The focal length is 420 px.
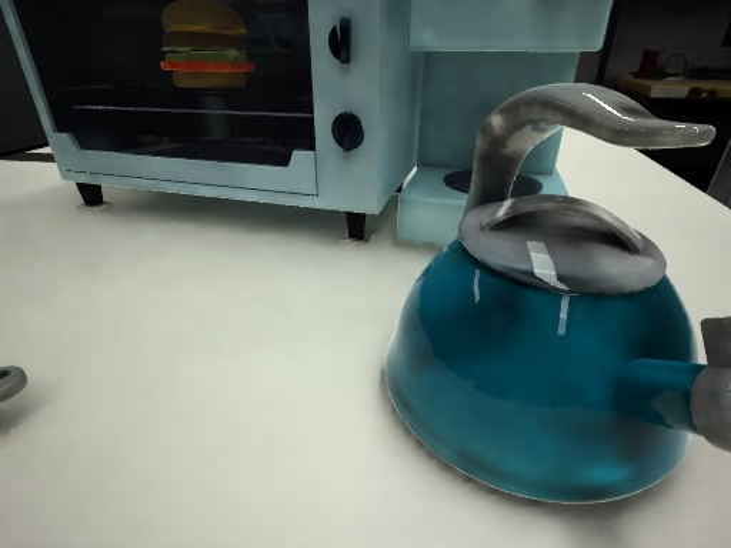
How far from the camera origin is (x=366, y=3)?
0.25 metres

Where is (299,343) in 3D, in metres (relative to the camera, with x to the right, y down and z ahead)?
(-0.036, 0.037, 0.224)

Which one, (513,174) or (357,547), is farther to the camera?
(513,174)

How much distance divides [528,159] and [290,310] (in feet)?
0.81

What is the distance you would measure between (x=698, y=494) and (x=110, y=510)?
207 mm

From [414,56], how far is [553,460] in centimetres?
33.1

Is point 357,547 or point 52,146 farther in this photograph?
point 52,146

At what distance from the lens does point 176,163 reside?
0.34 meters

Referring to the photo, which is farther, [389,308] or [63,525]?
[389,308]

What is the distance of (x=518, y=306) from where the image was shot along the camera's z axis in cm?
13.6

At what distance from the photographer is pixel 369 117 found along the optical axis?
0.913 ft

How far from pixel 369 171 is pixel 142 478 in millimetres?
222

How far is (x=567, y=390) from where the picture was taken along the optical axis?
12.8 centimetres

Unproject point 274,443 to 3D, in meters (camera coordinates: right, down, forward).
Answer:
(-0.037, 0.068, 0.168)

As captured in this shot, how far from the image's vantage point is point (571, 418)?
0.13 m

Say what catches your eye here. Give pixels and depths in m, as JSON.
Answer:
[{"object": "grey lid", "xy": [558, 244], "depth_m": 0.148}, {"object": "teal kettle", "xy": [474, 328], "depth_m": 0.142}]

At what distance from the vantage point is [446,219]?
31.2 centimetres

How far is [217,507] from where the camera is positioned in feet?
0.47
